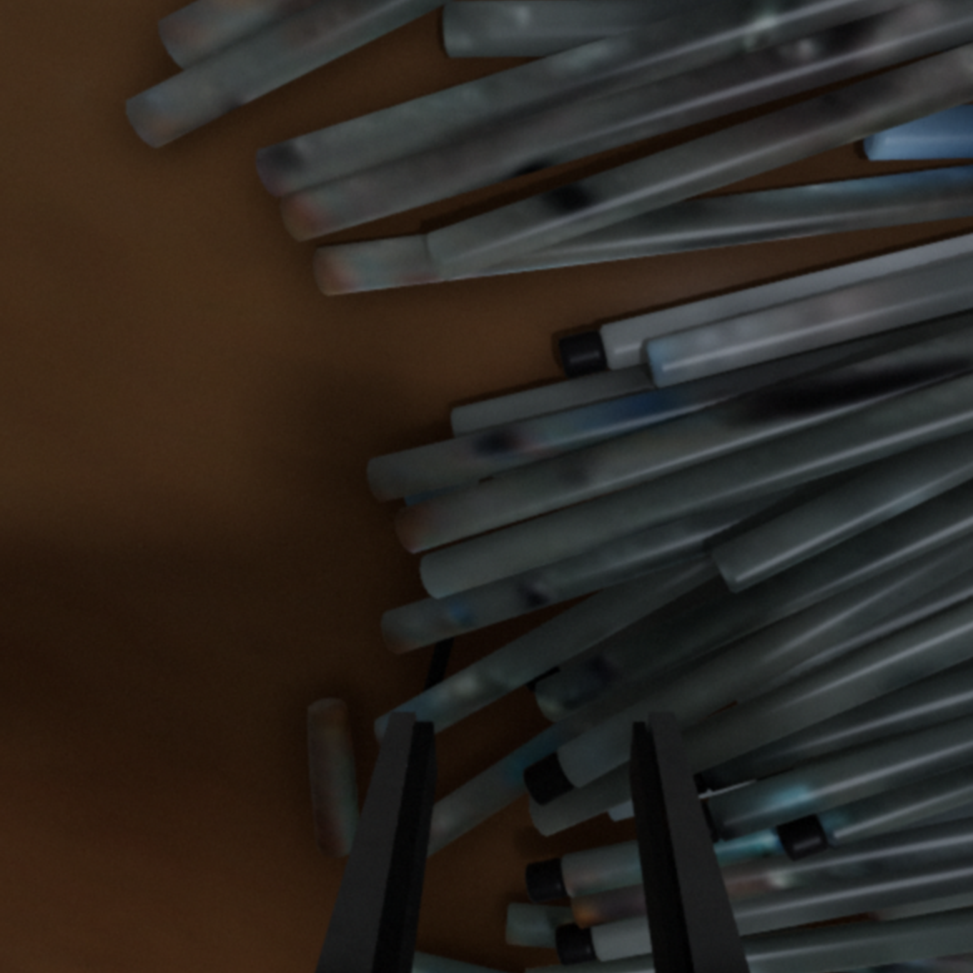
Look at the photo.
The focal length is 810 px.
**Question:** please estimate depth for the short grey cylinder @ (x=338, y=800)
[inches]
**Answer:** 7.5 in

**Question:** From the tips of the fingers, how far is it to the grey tube @ (x=742, y=804) in inches?
**Answer:** 2.4 in

**Question:** Is the short grey cylinder @ (x=338, y=800) rightward of where the gripper currently is? Write 1 for yes and 0 for no.
**Answer:** 0

**Question:** What's the z-distance of the spot at (x=875, y=584) from the camera in inches?
**Answer:** 6.4 in

**Question:** What three-part shift, in the hand's frame, reaches the spot at (x=175, y=110) in inches?
**Answer:** Left by 2.7 in / up by 3.6 in / forward by 2.8 in

**Question:** The spot at (x=875, y=584) is the target. How far do I shift sideways and vertically to align in inches?
**Answer:** Right by 2.7 in / up by 0.3 in

